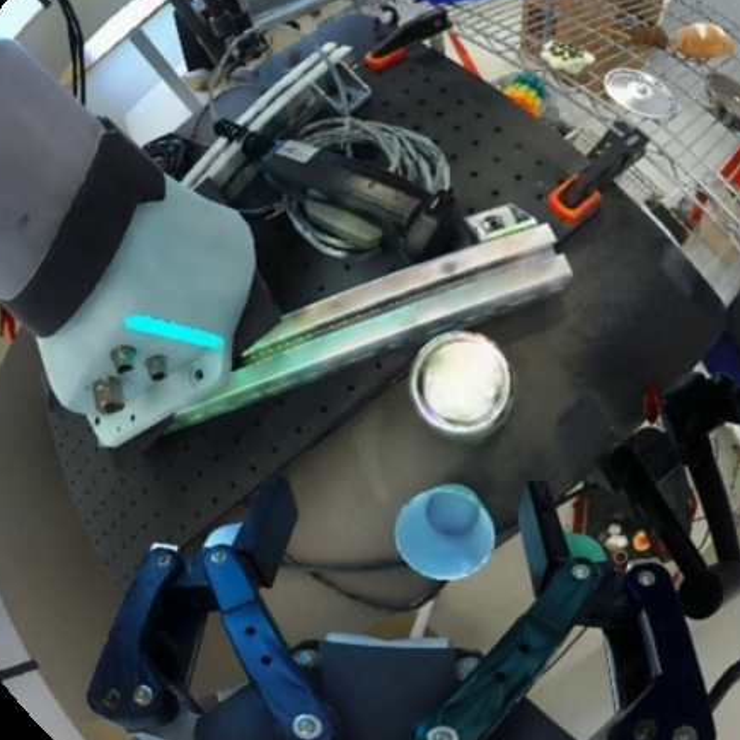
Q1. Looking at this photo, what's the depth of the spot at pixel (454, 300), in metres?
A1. 0.215

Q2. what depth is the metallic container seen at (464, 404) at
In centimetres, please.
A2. 19.0

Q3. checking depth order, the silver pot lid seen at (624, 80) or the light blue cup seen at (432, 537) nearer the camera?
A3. light blue cup

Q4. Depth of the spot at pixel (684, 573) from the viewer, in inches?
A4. 5.0

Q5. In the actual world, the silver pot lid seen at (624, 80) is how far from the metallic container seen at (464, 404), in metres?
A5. 0.451

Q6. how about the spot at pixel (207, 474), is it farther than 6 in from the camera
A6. Yes

